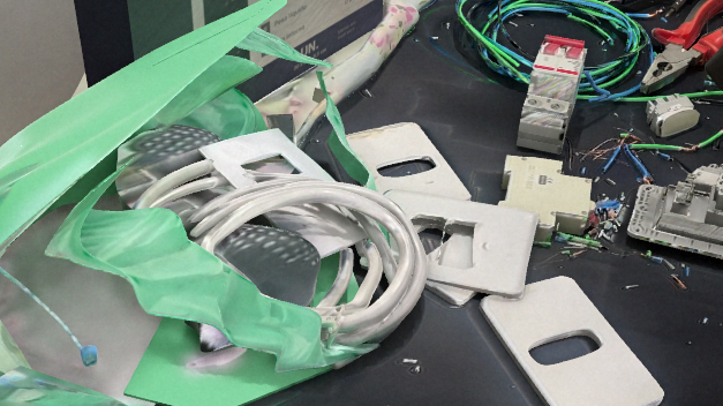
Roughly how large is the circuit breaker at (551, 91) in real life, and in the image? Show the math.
Real span: about 9.2 cm
Edge pixels: (538, 149), (565, 38)
Span in pixels = sqrt((565 - 538)^2 + (149 - 38)^2) = 114 px
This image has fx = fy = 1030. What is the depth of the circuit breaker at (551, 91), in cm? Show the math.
Depth = focal length * real span / span in pixels = 1030 * 9.2 / 114 = 83.1 cm
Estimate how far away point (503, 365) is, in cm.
67.1
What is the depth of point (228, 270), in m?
0.590
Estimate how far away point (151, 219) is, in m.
0.583
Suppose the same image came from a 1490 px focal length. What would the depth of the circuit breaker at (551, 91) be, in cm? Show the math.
Depth = focal length * real span / span in pixels = 1490 * 9.2 / 114 = 120.2 cm
